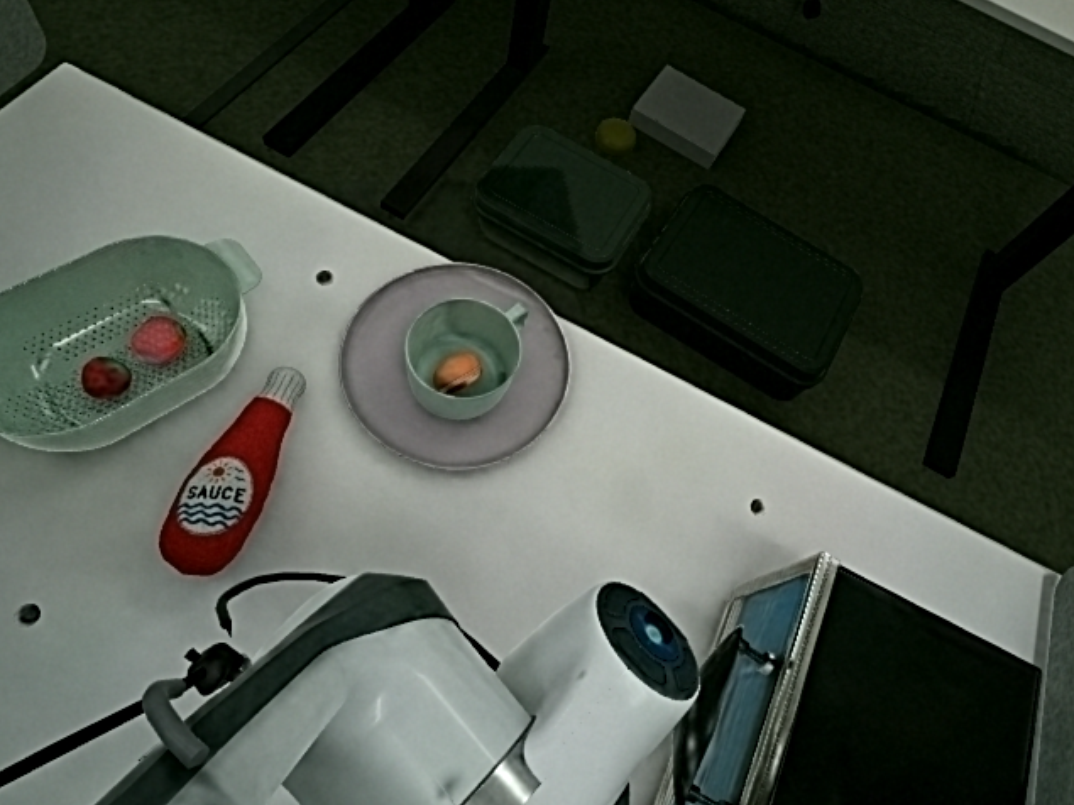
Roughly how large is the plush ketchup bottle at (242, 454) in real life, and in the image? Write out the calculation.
True span ~ 22.7 cm
Opposite edges: (183, 574), (287, 367)
Span in the image = sqrt((287 - 183)**2 + (574 - 367)**2) = 232 px
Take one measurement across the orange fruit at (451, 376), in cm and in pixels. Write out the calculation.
True span ~ 5.7 cm
Opposite edges: (435, 387), (478, 358)
Span in the image = sqrt((478 - 435)**2 + (387 - 358)**2) = 52 px
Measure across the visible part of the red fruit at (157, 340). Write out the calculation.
True span ~ 5.5 cm
Opposite edges: (138, 359), (177, 321)
Span in the image = sqrt((177 - 138)**2 + (359 - 321)**2) = 54 px
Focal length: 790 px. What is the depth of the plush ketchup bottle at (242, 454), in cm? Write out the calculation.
Distance = focal length * true span / span in the image = 790 * 22.7 / 232 = 77.3 cm
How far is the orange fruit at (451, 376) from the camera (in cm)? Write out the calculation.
Distance = focal length * true span / span in the image = 790 * 5.7 / 52 = 86.6 cm
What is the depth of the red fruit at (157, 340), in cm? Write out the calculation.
Distance = focal length * true span / span in the image = 790 * 5.5 / 54 = 80.5 cm
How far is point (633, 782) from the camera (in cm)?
78.1
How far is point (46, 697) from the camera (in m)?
0.71
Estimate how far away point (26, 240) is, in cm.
91.0
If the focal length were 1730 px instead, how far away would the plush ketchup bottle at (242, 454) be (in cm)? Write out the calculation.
Distance = focal length * true span / span in the image = 1730 * 22.7 / 232 = 169.3 cm
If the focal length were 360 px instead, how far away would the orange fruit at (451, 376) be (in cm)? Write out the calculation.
Distance = focal length * true span / span in the image = 360 * 5.7 / 52 = 39.5 cm
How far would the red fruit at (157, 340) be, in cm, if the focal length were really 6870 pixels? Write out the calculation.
Distance = focal length * true span / span in the image = 6870 * 5.5 / 54 = 699.7 cm
